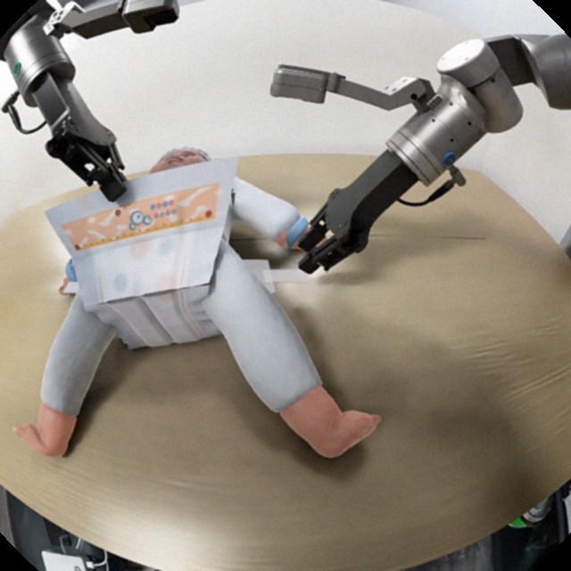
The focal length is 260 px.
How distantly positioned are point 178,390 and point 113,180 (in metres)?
0.20

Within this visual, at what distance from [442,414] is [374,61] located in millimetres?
767

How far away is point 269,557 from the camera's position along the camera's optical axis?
4.67 inches

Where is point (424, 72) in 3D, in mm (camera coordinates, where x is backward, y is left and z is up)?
(-475, -384, 590)

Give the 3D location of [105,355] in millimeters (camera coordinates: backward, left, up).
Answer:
(-245, 209, -82)

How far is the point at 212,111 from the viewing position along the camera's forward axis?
0.58m

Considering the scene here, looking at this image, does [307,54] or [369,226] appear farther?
[307,54]

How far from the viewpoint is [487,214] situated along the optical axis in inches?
17.79

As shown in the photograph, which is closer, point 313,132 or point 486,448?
point 486,448

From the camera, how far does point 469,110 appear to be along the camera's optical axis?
13.6 cm

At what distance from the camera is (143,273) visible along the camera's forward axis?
0.19 m

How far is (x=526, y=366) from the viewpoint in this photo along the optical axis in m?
0.21

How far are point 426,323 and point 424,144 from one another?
0.19 metres

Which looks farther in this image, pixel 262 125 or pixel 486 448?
pixel 262 125

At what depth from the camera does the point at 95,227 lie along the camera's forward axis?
0.610 ft

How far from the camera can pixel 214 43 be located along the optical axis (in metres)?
0.44

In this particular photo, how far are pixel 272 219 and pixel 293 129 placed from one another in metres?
0.47
